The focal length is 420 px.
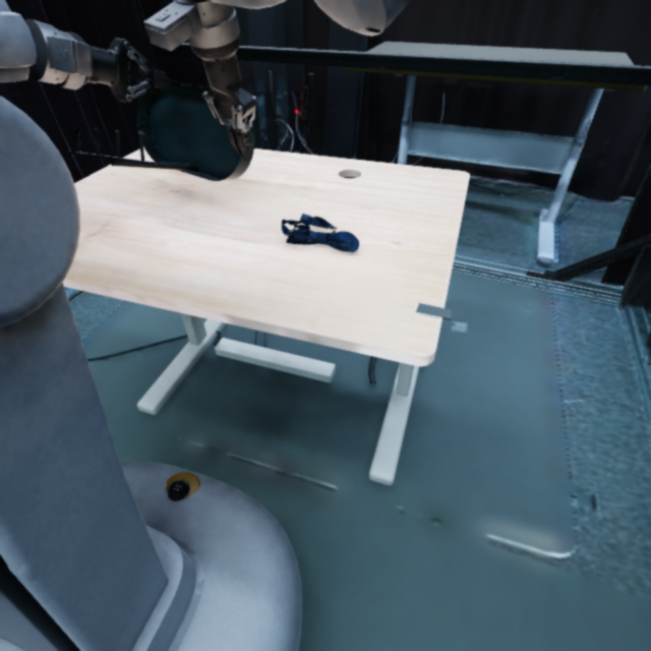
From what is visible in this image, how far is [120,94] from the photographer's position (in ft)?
2.320

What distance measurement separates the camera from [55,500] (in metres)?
0.363

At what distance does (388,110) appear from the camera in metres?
2.350

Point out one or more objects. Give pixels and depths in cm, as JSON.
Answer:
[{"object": "dark blue bow tie", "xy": [351, 241], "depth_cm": 67.9}, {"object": "black stand", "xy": [199, 141], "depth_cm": 81.8}]

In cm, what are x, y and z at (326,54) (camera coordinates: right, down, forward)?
(0.2, -94.3, 145.2)

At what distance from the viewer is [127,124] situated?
202.5 centimetres

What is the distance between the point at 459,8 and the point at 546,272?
1.399 meters

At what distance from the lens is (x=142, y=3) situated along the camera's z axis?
68.89 inches

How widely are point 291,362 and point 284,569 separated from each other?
0.683 meters

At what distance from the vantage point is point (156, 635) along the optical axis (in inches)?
21.73

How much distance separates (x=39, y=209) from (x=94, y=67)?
538mm

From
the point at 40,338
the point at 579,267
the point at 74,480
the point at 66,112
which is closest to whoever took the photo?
the point at 40,338

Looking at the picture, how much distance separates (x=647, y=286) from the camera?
1.431 m

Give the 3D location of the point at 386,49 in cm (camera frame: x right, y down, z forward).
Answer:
(26.2, -119.4, 180.4)

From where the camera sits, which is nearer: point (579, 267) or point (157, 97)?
point (157, 97)

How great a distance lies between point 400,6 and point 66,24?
197.5cm

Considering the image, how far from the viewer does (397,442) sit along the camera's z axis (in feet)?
3.581

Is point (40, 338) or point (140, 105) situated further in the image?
point (140, 105)
